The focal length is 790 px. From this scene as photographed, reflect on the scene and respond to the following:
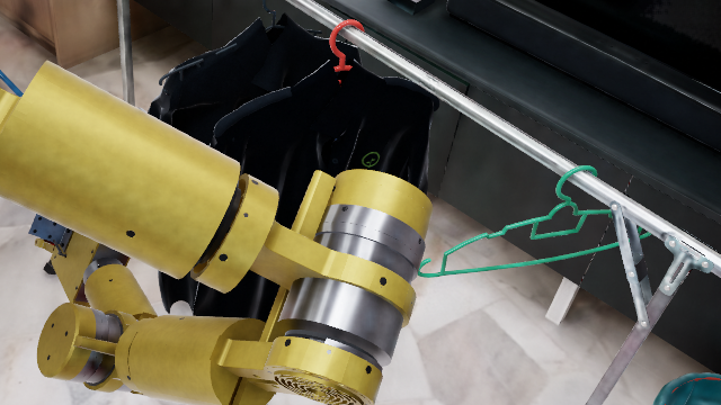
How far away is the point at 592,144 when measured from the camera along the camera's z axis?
152.4 cm

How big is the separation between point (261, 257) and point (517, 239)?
4.387 ft

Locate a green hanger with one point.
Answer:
[587,168]

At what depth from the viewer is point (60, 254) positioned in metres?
0.850

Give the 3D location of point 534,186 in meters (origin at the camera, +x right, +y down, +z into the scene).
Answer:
(0.366, -0.034, 1.665)

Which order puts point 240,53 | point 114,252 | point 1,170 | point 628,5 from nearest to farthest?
point 1,170 → point 114,252 → point 240,53 → point 628,5

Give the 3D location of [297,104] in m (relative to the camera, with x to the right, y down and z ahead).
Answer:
(-0.095, -0.151, 1.208)

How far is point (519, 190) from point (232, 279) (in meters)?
1.294

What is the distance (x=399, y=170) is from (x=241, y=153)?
327mm

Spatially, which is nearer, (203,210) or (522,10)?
(203,210)

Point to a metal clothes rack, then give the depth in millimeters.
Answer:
(651,307), 987 millimeters

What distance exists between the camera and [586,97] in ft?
5.396

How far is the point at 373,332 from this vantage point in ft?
1.597

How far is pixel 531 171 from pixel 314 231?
1.198 meters

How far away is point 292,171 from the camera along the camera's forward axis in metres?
1.311

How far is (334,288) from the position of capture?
49.0cm

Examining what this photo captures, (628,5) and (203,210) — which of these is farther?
(628,5)

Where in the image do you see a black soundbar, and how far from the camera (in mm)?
(650, 87), 1571 mm

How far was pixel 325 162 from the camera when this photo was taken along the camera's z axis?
133.5 centimetres

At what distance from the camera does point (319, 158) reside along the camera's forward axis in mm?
1293
